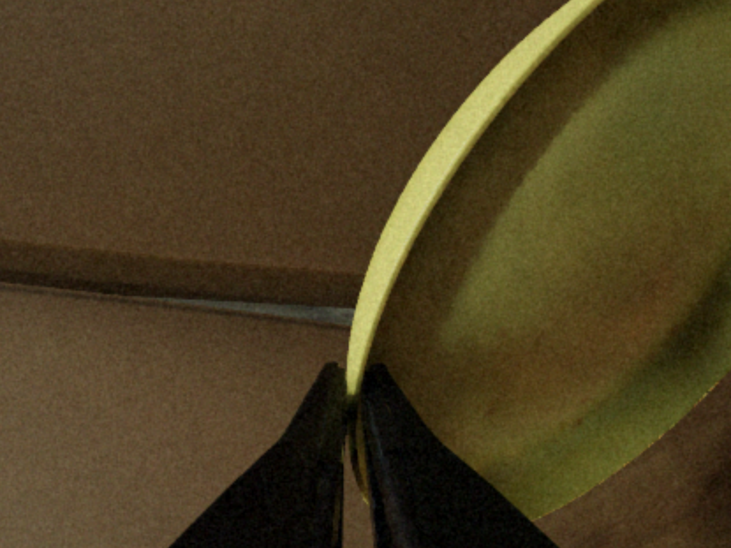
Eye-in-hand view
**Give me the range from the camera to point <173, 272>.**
50.9 centimetres

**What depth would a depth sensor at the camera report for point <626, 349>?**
16.8 centimetres

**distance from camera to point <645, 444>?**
17.6 centimetres

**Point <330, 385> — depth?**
8.2 centimetres

